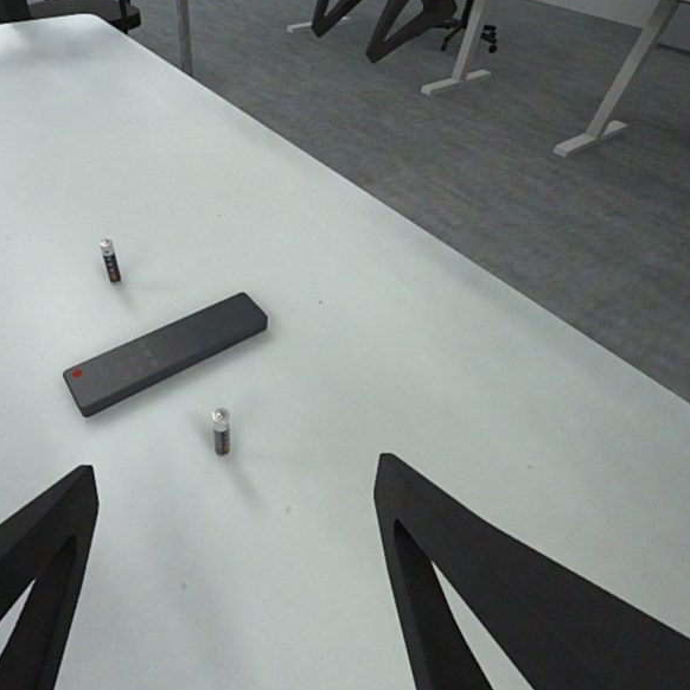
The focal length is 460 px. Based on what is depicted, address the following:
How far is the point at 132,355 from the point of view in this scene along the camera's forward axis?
0.31 meters

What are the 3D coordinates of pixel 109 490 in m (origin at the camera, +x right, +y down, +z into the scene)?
(-0.144, 0.087, 0.259)

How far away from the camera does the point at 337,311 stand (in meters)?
0.39

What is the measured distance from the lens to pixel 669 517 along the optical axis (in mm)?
326

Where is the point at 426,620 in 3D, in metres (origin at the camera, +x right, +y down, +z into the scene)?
(0.013, 0.052, 0.096)

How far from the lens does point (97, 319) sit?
0.34m

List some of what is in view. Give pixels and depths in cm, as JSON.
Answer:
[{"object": "dark grey remote control", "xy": [91, 377], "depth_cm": 28.8}]

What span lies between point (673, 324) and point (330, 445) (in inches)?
71.87

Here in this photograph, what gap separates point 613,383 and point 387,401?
176 mm

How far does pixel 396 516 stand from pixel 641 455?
310 millimetres

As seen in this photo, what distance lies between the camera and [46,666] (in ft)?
0.26

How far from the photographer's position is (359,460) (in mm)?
307

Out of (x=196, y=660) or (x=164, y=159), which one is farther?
(x=164, y=159)

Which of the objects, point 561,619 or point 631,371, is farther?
point 631,371

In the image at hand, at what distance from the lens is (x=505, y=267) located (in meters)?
1.84

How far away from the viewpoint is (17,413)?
0.901ft

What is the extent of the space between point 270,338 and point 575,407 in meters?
0.23

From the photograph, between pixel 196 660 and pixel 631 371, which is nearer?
pixel 196 660
